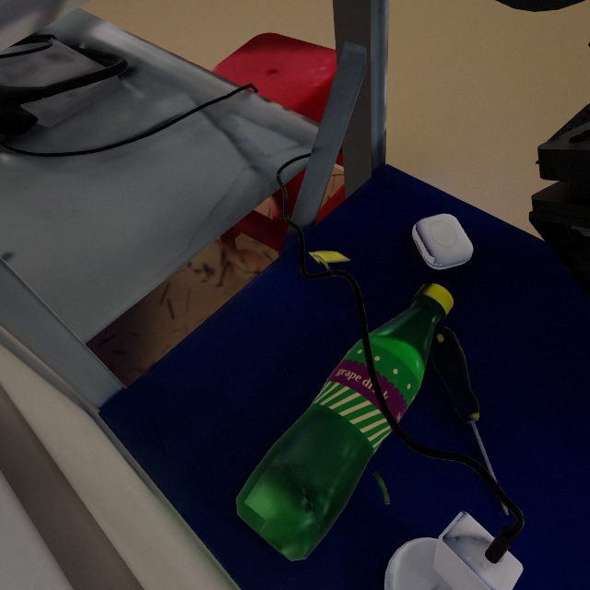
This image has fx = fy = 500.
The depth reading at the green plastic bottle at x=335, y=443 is 33.1 centimeters.
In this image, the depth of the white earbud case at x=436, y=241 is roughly 46.9 centimeters.
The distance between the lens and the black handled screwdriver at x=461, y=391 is 38.6 centimeters.
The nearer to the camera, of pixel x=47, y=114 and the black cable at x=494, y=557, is the black cable at x=494, y=557.
